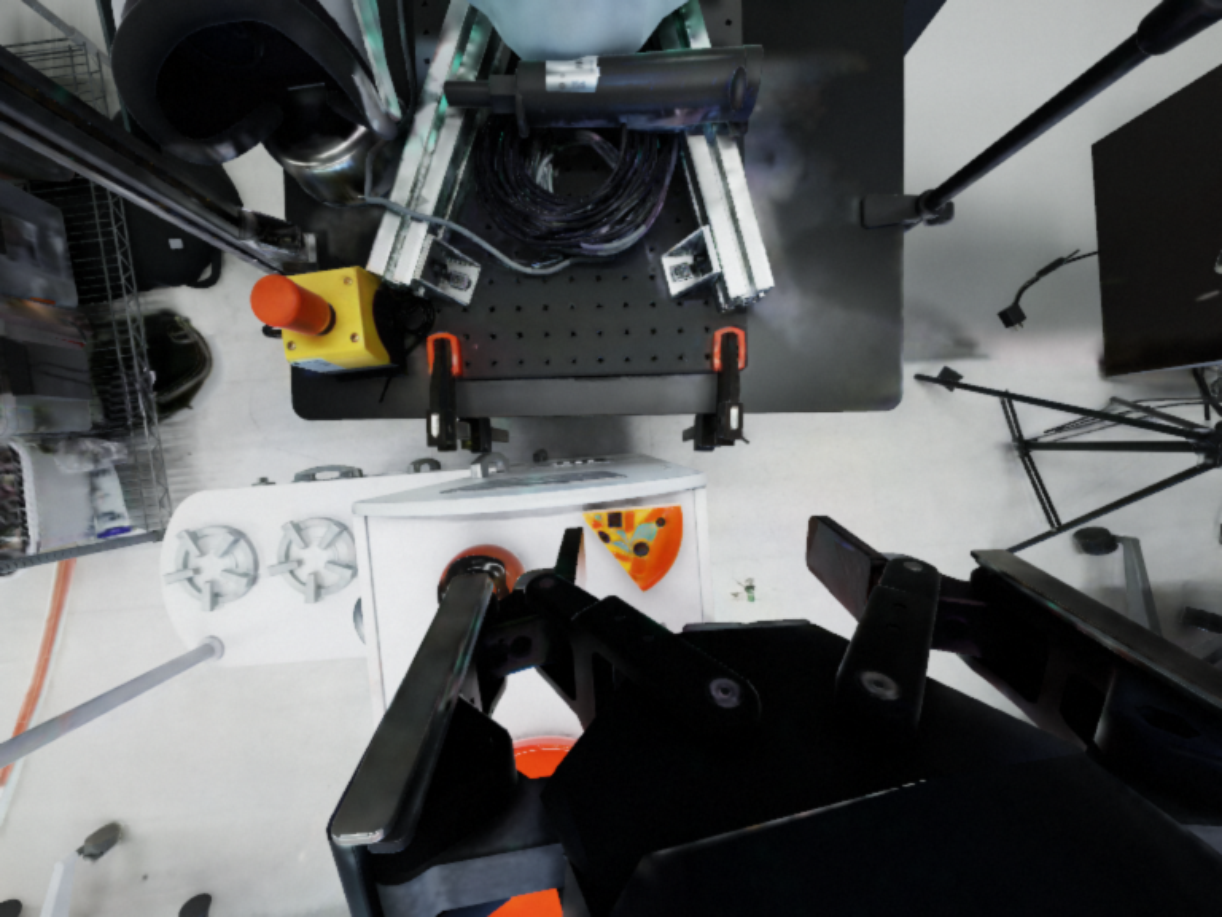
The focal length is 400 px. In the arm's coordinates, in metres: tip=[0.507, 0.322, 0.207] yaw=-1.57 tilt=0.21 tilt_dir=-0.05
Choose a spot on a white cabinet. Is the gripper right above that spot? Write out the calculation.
White cabinet: pixel (659, 479)
Where the gripper would land: (656, 494)
Offset right in the image ≈ -0.001 m
Offset up in the image ≈ 0.014 m
Image right, in the arm's axes = (cos(yaw), sin(yaw)) = (cos(-1.57), sin(-1.57)) = (0.001, -1.000)
Image up, in the arm's axes = (-sin(yaw), cos(yaw)) = (1.000, 0.001)
Move = offset right · image right + offset up · image up = -0.001 · (0.001, -1.000) + 0.014 · (1.000, 0.001) = (0.014, 0.001) m
Target = tip + move = (0.507, 0.322) + (0.014, 0.001) = (0.521, 0.323) m
Length of the move = √(0.014² + 0.001²) = 0.014 m
Lined up (within 0.02 m)? 0.014 < 0.02, so yes
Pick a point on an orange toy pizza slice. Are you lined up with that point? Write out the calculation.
Orange toy pizza slice: pixel (643, 540)
Where the gripper would land: (656, 494)
Offset right in the image ≈ -0.012 m
Offset up in the image ≈ -0.028 m
Image right, in the arm's axes = (cos(yaw), sin(yaw)) = (cos(-1.57), sin(-1.57)) = (0.001, -1.000)
Image up, in the arm's axes = (-sin(yaw), cos(yaw)) = (1.000, 0.001)
Move = offset right · image right + offset up · image up = -0.012 · (0.001, -1.000) + (-0.028) · (1.000, 0.001) = (-0.028, 0.012) m
Target = tip + move = (0.507, 0.322) + (-0.028, 0.012) = (0.479, 0.334) m
Length of the move = √((-0.028)² + 0.012²) = 0.030 m
Lined up (within 0.02 m)? 0.030 ≥ 0.02, so no
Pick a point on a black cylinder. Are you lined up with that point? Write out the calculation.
Black cylinder: pixel (689, 102)
Where the gripper would land: (656, 494)
Offset right in the image ≈ 0.043 m
Offset up in the image ≈ 0.297 m
Image right, in the arm's axes = (cos(yaw), sin(yaw)) = (cos(-1.57), sin(-1.57)) = (0.001, -1.000)
Image up, in the arm's axes = (-sin(yaw), cos(yaw)) = (1.000, 0.001)
Move = offset right · image right + offset up · image up = 0.043 · (0.001, -1.000) + 0.297 · (1.000, 0.001) = (0.297, -0.043) m
Target = tip + move = (0.507, 0.322) + (0.297, -0.043) = (0.804, 0.279) m
Length of the move = √(0.297² + (-0.043)²) = 0.300 m
Lined up (within 0.02 m)? 0.300 ≥ 0.02, so no
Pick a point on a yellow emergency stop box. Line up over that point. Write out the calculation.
Yellow emergency stop box: pixel (355, 322)
Where the gripper would land: (656, 494)
Offset right in the image ≈ -0.237 m
Offset up in the image ≈ 0.150 m
Image right, in the arm's axes = (cos(yaw), sin(yaw)) = (cos(-1.57), sin(-1.57)) = (0.001, -1.000)
Image up, in the arm's axes = (-sin(yaw), cos(yaw)) = (1.000, 0.001)
Move = offset right · image right + offset up · image up = -0.237 · (0.001, -1.000) + 0.150 · (1.000, 0.001) = (0.150, 0.237) m
Target = tip + move = (0.507, 0.322) + (0.150, 0.237) = (0.657, 0.559) m
Length of the move = √(0.150² + 0.237²) = 0.280 m
Lined up before the move (within 0.02 m)? 0.280 ≥ 0.02, so no
